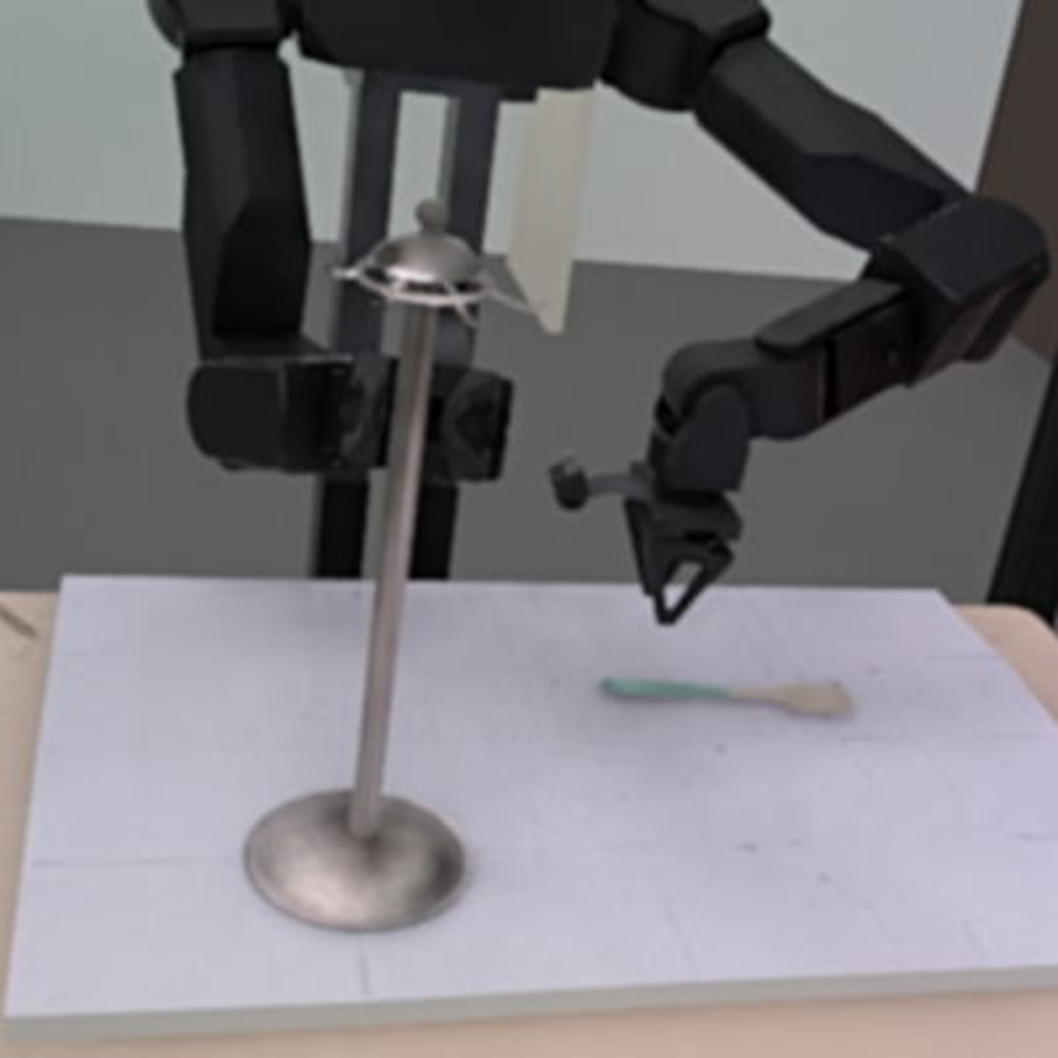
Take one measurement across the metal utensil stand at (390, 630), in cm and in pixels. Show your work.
Physical size ~ 43.5 cm
Edge pixels: (348, 930), (449, 216)
Size in pixels = sqrt((449 - 348)**2 + (930 - 216)**2) = 721 px
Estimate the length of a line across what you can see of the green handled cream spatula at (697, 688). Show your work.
Physical size ~ 20.6 cm
Edge pixels: (600, 681), (851, 700)
Size in pixels = sqrt((851 - 600)**2 + (700 - 681)**2) = 252 px
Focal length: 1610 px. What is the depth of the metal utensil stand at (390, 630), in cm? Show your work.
Distance = focal length * physical size / size in pixels = 1610 * 43.5 / 721 = 97.1 cm
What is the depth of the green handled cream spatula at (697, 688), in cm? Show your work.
Distance = focal length * physical size / size in pixels = 1610 * 20.6 / 252 = 131.6 cm
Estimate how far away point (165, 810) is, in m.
1.054
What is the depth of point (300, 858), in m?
1.005
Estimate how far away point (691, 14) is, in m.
1.375
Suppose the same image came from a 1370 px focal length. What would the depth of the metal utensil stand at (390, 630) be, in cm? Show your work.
Distance = focal length * physical size / size in pixels = 1370 * 43.5 / 721 = 82.7 cm
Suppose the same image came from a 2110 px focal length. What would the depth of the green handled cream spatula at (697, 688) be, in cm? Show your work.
Distance = focal length * physical size / size in pixels = 2110 * 20.6 / 252 = 172.5 cm
